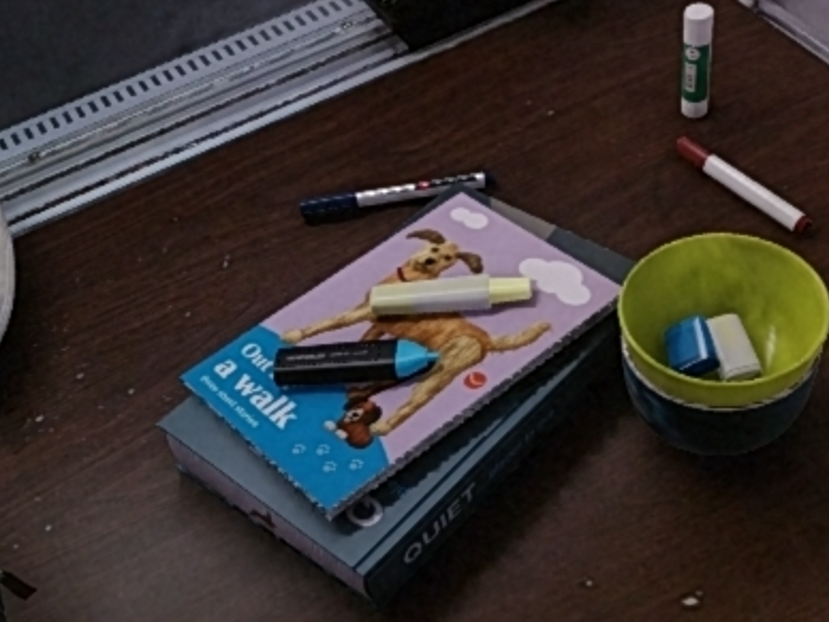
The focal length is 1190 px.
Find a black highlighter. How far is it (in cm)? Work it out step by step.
Position in the image: (330, 364)
Opposite edges: (273, 368), (439, 355)
Size in the image = sqrt((439 - 273)^2 + (368 - 355)^2) = 167 px
Actual size ≈ 9.7 cm
Depth = focal length * actual size / size in the image = 1190 * 9.7 / 167 = 69.1 cm
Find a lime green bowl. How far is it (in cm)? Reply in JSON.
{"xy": [697, 278], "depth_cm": 69.6}
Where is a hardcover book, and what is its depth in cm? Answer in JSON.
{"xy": [210, 447], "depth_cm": 68.8}
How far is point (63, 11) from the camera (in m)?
1.073
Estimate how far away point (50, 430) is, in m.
0.768
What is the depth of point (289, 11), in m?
1.030
